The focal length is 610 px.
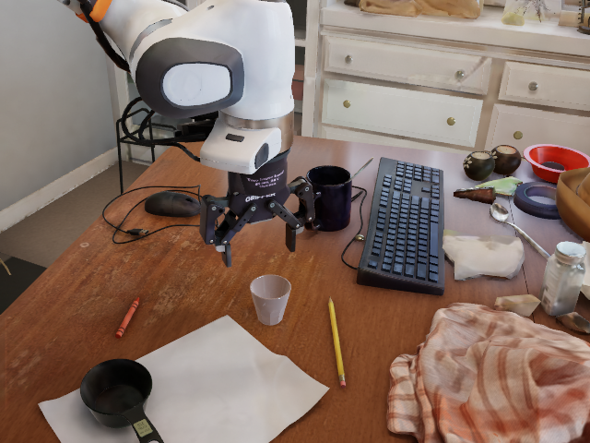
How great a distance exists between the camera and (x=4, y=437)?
698 millimetres

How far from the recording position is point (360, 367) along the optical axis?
0.809 meters

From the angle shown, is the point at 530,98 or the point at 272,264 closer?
the point at 272,264

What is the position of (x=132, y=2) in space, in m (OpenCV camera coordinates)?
(-0.181, -0.244, 0.676)

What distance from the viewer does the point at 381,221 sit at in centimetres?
108.1

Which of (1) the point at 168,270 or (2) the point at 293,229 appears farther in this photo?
(1) the point at 168,270

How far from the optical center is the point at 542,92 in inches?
88.35

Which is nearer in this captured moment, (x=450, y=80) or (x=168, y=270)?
(x=168, y=270)

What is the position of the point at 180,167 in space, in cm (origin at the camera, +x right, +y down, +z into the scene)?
(-24.9, -11.7, 131.4)

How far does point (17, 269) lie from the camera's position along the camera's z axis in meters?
2.314

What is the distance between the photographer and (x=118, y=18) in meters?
0.679

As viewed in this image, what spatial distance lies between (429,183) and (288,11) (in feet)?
2.287

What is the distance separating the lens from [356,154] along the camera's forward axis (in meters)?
1.397

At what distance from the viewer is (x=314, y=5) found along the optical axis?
2461 millimetres

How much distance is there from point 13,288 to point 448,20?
189.5 cm

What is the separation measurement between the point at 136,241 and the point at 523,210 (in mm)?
734

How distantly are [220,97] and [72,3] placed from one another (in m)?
0.194

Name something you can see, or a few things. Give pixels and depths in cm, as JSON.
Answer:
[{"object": "dark tape roll", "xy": [522, 189], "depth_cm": 121.6}, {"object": "small translucent cup", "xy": [271, 305], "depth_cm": 84.5}, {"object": "black measuring cup", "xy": [111, 392], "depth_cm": 75.3}, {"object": "glass jar", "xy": [564, 298], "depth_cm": 89.4}, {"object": "dark flower candle holder", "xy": [510, 165], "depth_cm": 129.3}, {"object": "black keyboard", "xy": [402, 204], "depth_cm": 114.9}]
